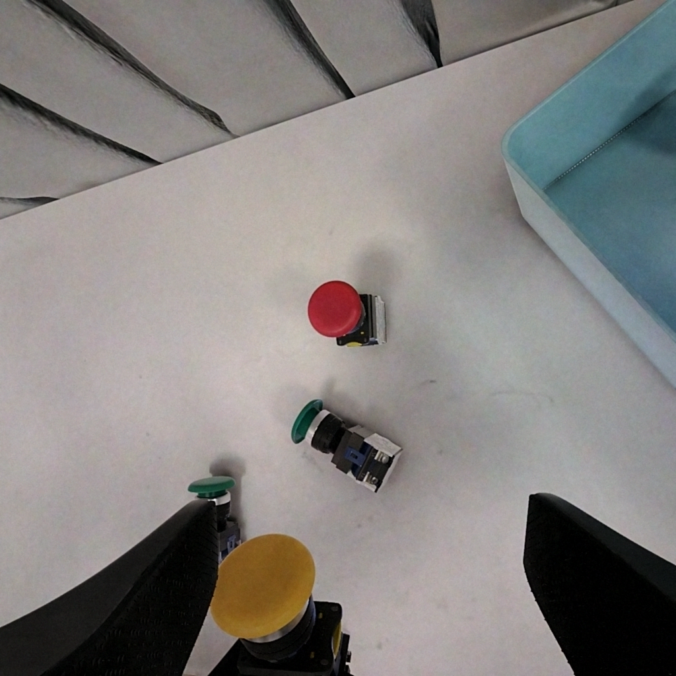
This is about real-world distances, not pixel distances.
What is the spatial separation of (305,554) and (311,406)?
18.9cm

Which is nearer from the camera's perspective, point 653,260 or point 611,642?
point 611,642

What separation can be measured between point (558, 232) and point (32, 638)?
0.281 metres

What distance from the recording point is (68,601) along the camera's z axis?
73 mm

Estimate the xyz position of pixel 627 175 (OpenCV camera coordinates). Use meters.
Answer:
(0.195, -0.109, 0.315)

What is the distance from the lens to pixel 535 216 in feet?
0.957

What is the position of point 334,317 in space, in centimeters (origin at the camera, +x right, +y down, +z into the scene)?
(-0.2, -1.4, 30.5)

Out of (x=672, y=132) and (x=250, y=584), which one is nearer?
(x=250, y=584)

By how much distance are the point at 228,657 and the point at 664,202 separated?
13.99 inches

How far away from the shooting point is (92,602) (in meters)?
0.073

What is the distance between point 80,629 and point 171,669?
3.6 centimetres

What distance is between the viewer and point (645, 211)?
308 millimetres

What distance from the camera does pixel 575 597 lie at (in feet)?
0.306

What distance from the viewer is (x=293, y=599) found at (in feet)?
0.501

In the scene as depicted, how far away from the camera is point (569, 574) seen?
9.6 cm

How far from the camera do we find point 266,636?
15.7cm

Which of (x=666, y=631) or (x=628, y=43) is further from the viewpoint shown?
(x=628, y=43)

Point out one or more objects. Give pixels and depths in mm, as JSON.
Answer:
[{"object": "red button", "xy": [332, 311], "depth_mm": 306}, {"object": "green button", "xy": [362, 447], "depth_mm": 334}]
